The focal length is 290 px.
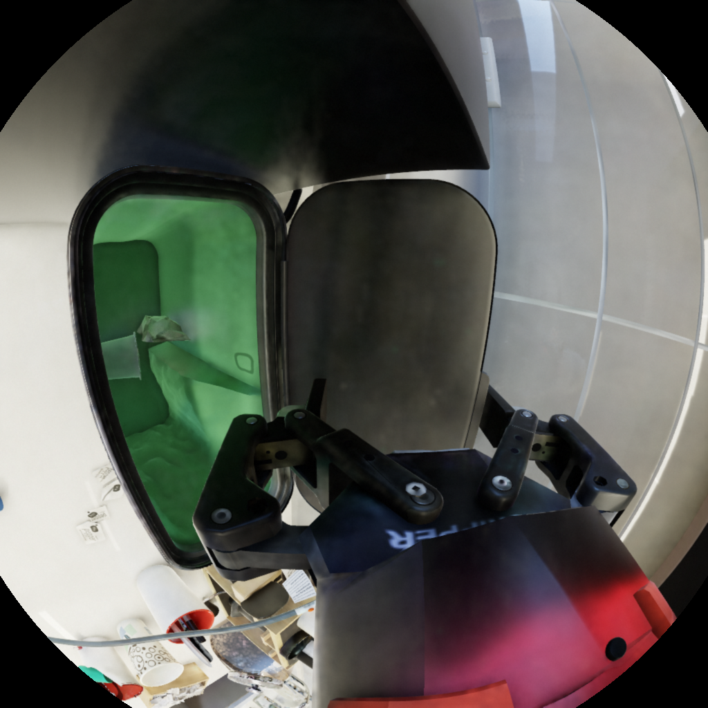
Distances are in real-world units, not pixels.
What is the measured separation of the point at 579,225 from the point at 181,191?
0.27m

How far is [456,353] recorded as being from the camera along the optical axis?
139 millimetres

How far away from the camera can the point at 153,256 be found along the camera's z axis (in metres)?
0.25

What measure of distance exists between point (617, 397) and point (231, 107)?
295 millimetres

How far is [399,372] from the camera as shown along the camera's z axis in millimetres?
153

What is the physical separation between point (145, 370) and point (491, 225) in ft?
1.15

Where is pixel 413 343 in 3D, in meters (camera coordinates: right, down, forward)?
(0.030, -0.005, 0.146)

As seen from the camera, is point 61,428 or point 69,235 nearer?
point 69,235

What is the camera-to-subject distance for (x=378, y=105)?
0.210ft

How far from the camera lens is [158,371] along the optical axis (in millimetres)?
259

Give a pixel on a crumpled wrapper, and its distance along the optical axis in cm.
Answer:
[149, 324], 22.5 cm

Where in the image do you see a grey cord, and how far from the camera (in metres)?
(213, 631), 0.191 metres

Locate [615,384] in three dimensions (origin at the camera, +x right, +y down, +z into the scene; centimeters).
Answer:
(21.0, 2.4, 16.3)

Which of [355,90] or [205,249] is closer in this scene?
[355,90]

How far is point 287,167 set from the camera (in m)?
0.12

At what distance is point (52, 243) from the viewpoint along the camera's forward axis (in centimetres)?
15.3

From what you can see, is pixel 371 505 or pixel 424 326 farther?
pixel 424 326

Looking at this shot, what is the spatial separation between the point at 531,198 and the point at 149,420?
0.46 m

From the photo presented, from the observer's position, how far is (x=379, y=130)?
0.259ft
